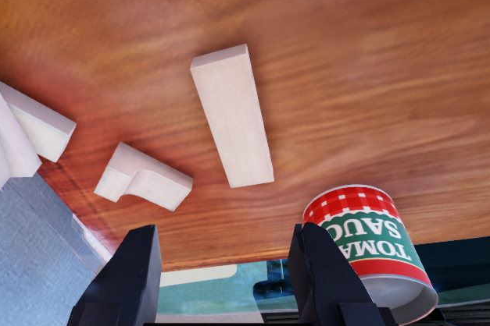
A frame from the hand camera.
Suppose you drive the end effector forward by 0.06 meters. Would you still come up short of the point at [118, 125]?
Yes.

How far forward until the jaws are level with the point at [290, 150] in m?
About 0.094 meters.

How far forward of the tool tip is the point at [372, 26], along the tool axis in m?
About 0.089 meters.

The gripper needs to line up with the point at [118, 125]; what side-to-side move does that take in m?
0.068 meters left.

lateral offset of the point at [290, 150] from the gripper fingers in m?
0.049 meters right.

